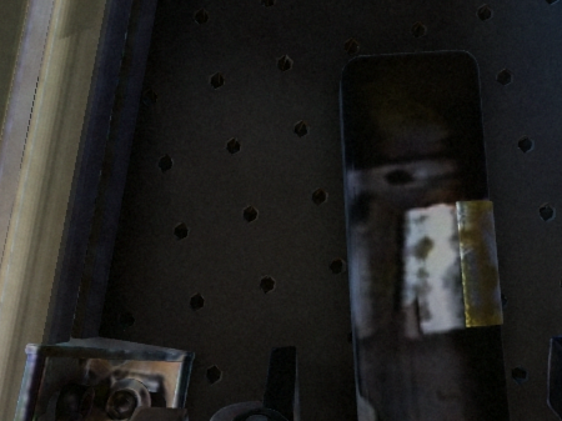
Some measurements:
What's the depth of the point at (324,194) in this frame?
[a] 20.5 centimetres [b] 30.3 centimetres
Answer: [a] 20.5 centimetres
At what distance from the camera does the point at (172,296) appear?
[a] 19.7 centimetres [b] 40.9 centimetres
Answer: [a] 19.7 centimetres
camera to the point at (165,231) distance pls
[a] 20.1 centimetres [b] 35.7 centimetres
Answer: [a] 20.1 centimetres
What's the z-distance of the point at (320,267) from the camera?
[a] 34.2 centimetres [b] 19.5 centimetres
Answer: [b] 19.5 centimetres
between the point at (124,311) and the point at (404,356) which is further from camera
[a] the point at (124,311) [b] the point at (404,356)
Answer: [a] the point at (124,311)
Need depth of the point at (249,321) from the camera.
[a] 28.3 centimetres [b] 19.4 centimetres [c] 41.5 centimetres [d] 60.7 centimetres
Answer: [b] 19.4 centimetres
